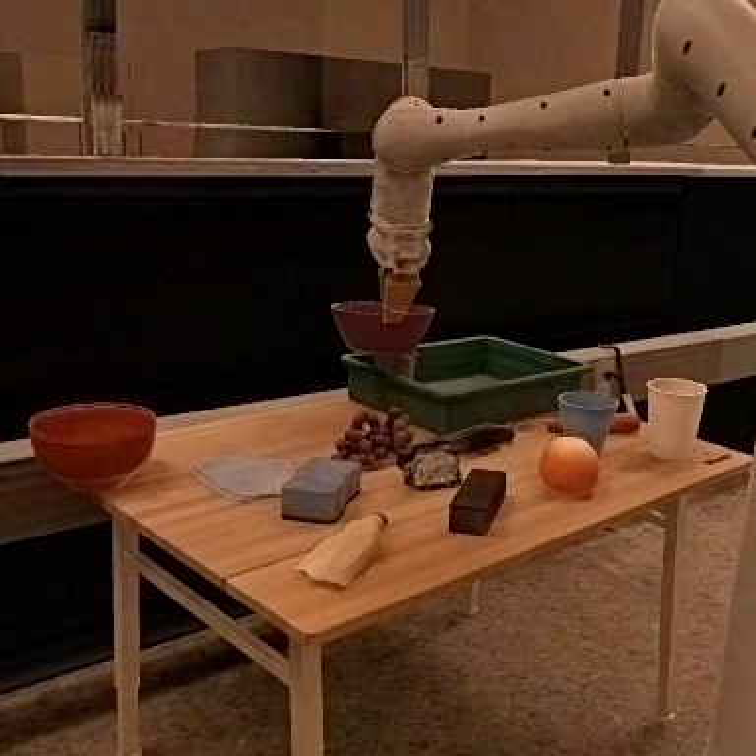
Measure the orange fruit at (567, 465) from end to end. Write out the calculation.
True size ≈ 7.8 cm
Edges: (539, 465), (600, 465)
Size in pixels = 600 - 539 = 61 px
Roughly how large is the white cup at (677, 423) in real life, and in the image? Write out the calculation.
True size ≈ 12.6 cm
Edges: (677, 378), (677, 460)
Size in pixels = 460 - 378 = 82 px
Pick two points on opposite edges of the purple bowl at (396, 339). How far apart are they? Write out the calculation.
True size ≈ 13.0 cm
Edges: (337, 326), (424, 333)
Size in pixels = √((424 - 337)² + (333 - 326)²) = 87 px
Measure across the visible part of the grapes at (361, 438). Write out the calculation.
True size ≈ 11.0 cm
Edges: (334, 442), (411, 432)
Size in pixels = √((411 - 334)² + (442 - 432)²) = 78 px
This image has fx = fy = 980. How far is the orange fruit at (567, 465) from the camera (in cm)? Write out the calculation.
Distance from the camera = focal length · true size / size in pixels = 980 · 7.8 / 61 = 125.3 cm
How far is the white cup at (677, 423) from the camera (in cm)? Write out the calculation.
Distance from the camera = focal length · true size / size in pixels = 980 · 12.6 / 82 = 150.6 cm
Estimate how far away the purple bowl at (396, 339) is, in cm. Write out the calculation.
Distance from the camera = focal length · true size / size in pixels = 980 · 13.0 / 87 = 146.4 cm
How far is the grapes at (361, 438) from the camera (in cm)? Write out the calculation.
Distance from the camera = focal length · true size / size in pixels = 980 · 11.0 / 78 = 138.2 cm
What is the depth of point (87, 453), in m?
1.117
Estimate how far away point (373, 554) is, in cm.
102.6
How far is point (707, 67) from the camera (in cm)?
106.4
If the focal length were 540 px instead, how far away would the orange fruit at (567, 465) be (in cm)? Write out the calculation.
Distance from the camera = focal length · true size / size in pixels = 540 · 7.8 / 61 = 69.0 cm
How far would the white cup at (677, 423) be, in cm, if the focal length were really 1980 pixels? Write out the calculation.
Distance from the camera = focal length · true size / size in pixels = 1980 · 12.6 / 82 = 304.2 cm
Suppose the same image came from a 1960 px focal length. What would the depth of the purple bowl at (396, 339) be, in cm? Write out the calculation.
Distance from the camera = focal length · true size / size in pixels = 1960 · 13.0 / 87 = 292.9 cm
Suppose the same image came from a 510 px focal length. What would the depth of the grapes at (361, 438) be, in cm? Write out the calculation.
Distance from the camera = focal length · true size / size in pixels = 510 · 11.0 / 78 = 71.9 cm
